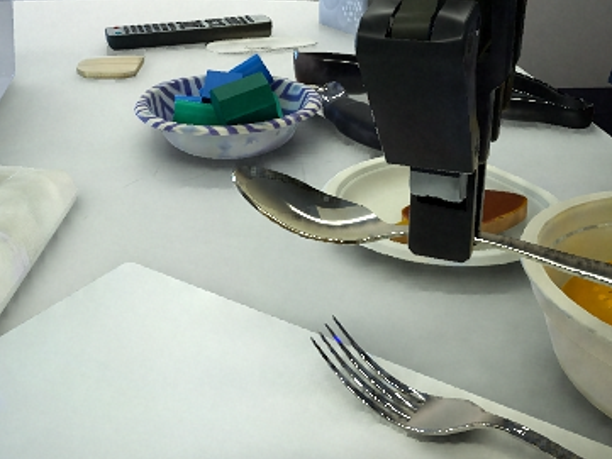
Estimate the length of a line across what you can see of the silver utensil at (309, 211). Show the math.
True size ~ 6.0 cm
Endpoints: (232, 180), (378, 240)
Size in the image = sqrt((378 - 232)**2 + (240 - 180)**2) = 158 px
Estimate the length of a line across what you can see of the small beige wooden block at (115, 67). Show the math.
True size ~ 7.0 cm
Endpoints: (76, 67), (141, 67)
Size in the image = 141 - 76 = 65 px
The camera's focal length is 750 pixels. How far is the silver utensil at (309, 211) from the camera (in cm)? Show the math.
Depth = focal length * true size / size in the image = 750 * 6.0 / 158 = 28.5 cm
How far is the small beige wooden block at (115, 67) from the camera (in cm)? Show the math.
Depth = focal length * true size / size in the image = 750 * 7.0 / 65 = 80.8 cm
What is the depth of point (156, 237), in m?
0.468
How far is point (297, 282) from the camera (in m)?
0.418
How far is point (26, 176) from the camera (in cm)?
48.8
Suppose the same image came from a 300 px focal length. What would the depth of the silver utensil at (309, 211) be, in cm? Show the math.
Depth = focal length * true size / size in the image = 300 * 6.0 / 158 = 11.4 cm
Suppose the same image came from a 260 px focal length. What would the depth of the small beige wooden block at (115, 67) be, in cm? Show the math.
Depth = focal length * true size / size in the image = 260 * 7.0 / 65 = 28.0 cm
